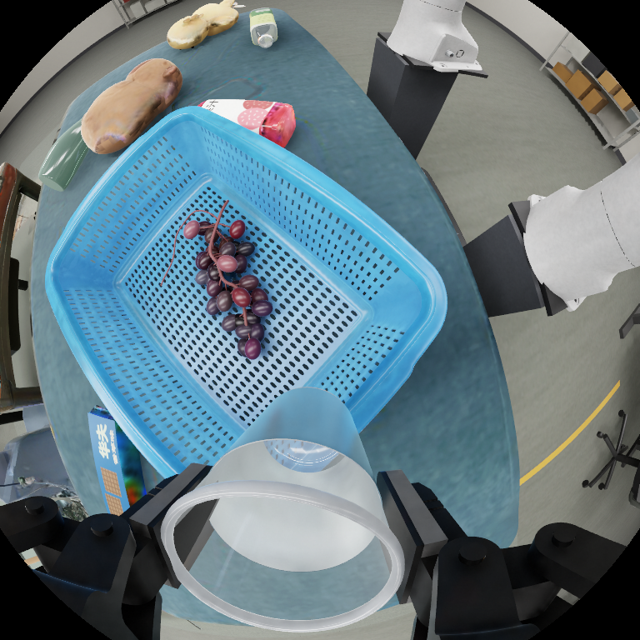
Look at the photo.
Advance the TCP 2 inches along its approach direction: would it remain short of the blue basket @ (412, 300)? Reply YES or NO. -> YES
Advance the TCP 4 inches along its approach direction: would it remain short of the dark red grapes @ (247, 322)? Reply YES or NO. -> YES
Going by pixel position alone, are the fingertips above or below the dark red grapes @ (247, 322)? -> Below
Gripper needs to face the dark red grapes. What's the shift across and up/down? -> Left 2.5 inches, then up 2.7 inches
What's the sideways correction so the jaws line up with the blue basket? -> Right 3.1 inches
